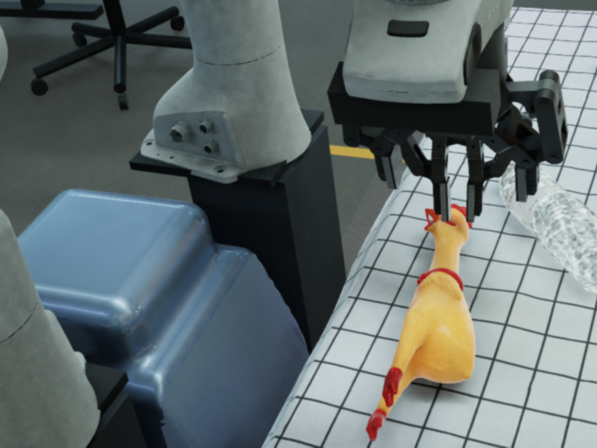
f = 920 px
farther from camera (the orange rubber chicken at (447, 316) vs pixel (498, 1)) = orange rubber chicken at (447, 316)
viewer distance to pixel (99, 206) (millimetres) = 1068
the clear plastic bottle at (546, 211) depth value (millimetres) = 916
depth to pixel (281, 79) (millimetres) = 1105
